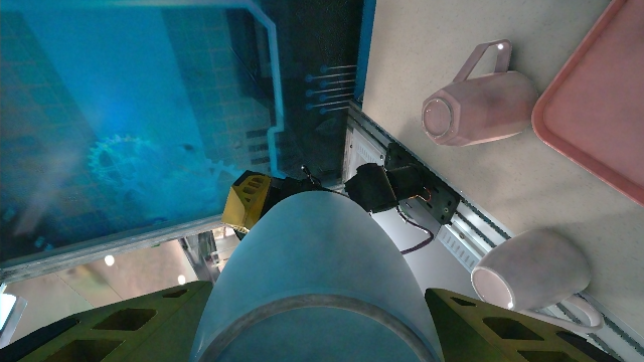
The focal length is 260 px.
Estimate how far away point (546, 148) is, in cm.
30.1
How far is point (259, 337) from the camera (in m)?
0.05
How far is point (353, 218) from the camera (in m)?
0.09
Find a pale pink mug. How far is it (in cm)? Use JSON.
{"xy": [523, 284], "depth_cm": 27.1}
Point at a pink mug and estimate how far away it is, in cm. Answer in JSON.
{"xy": [470, 104], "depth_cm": 27.1}
